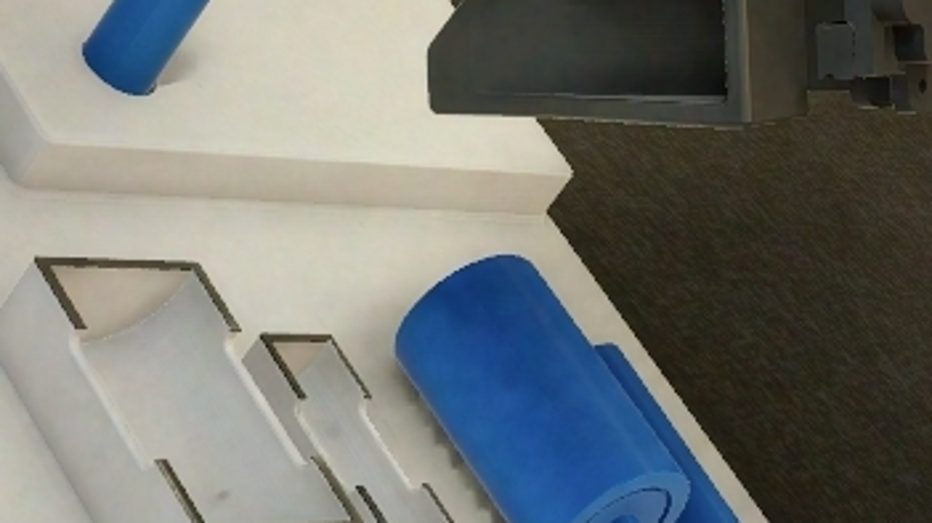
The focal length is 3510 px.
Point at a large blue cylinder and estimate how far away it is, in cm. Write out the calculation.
Location: (532, 431)
Edge pixels: (470, 468), (607, 369)
Apparent size = √((607 − 470)² + (468 − 369)²) = 169 px
True size ≈ 3.3 cm
Depth = focal length × true size ÷ apparent size = 3510 × 3.3 ÷ 169 = 68.5 cm
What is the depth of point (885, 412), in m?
0.813
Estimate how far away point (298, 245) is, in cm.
71.2
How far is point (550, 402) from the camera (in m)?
0.663
